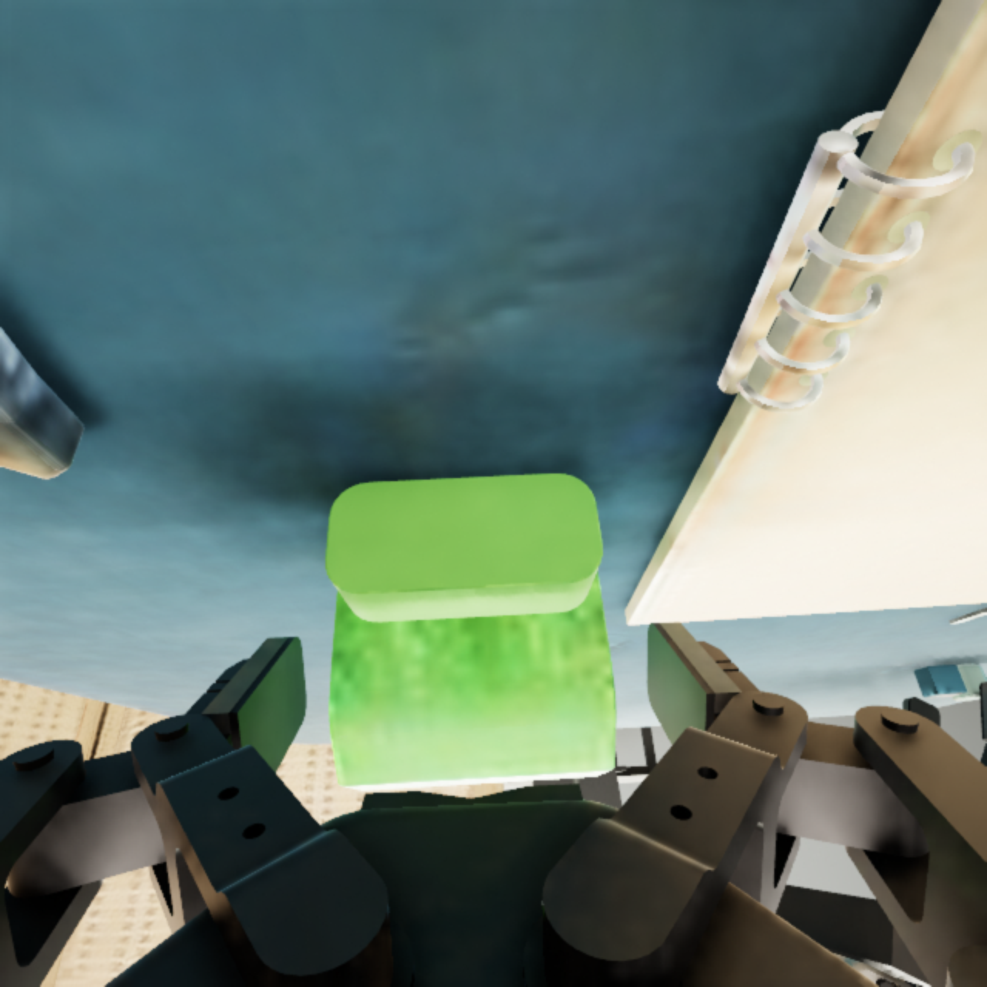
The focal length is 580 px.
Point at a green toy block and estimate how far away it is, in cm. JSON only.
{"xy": [508, 683], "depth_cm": 12.7}
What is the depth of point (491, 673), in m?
0.128
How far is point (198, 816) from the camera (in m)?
0.070
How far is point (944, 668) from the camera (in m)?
0.377
